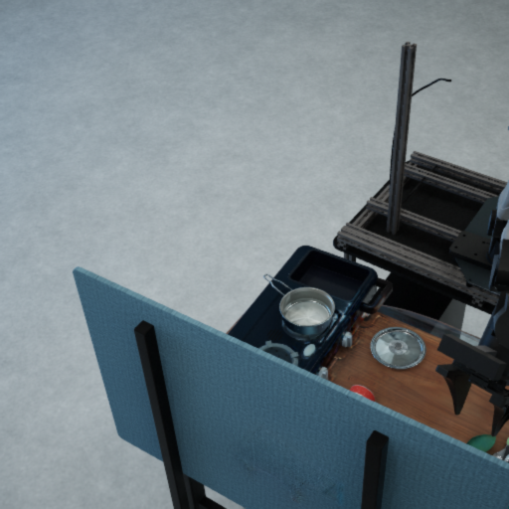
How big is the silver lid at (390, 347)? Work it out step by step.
True size ~ 9.9 cm
Edges: (371, 347), (426, 347)
Size in pixels = 426 - 371 = 55 px
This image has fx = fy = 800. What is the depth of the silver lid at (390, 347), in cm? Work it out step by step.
Depth = focal length * true size / size in pixels = 800 * 9.9 / 55 = 144.0 cm
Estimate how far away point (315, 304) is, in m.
1.463
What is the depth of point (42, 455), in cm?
212.9
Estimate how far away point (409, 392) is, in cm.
137.3
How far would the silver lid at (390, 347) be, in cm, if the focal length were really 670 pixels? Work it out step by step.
Depth = focal length * true size / size in pixels = 670 * 9.9 / 55 = 120.6 cm
